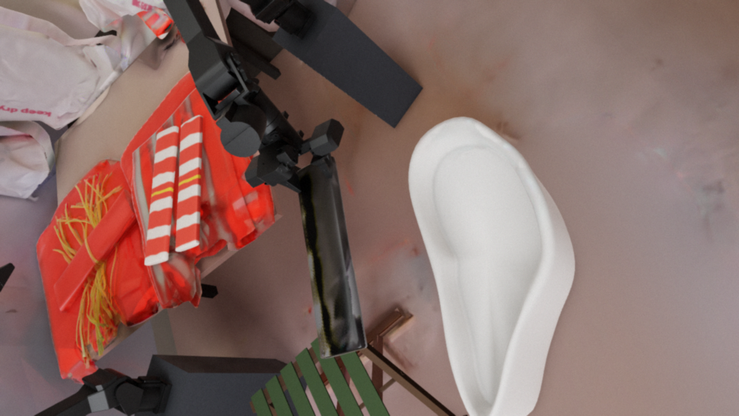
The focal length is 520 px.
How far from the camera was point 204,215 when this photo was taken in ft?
3.788

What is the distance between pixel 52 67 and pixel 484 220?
1378mm

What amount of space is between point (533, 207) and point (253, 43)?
1237 mm

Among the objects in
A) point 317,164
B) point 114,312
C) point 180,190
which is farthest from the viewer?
point 114,312

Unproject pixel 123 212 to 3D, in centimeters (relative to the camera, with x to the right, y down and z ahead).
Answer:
(-63.8, 1.3, 136.0)

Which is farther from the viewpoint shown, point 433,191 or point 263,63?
point 263,63

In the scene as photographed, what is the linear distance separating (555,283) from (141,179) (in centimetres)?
101.2

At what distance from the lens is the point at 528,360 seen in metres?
1.000

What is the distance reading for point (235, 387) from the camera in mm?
1249

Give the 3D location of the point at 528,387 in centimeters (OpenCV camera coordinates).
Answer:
(31.0, 34.9, 102.2)

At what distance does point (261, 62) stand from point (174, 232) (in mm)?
810

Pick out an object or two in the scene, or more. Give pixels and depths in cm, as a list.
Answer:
- open white container (517, 255): 104.8 cm
- stool (271, 407): 116.4 cm
- long black packet (330, 216): 86.5 cm

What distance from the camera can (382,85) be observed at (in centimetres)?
139.3

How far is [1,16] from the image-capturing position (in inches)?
58.49

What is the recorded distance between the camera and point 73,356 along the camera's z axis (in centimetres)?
137.2

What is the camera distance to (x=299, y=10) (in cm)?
117.2

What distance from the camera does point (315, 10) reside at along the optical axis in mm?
1211

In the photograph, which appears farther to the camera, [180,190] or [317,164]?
[180,190]
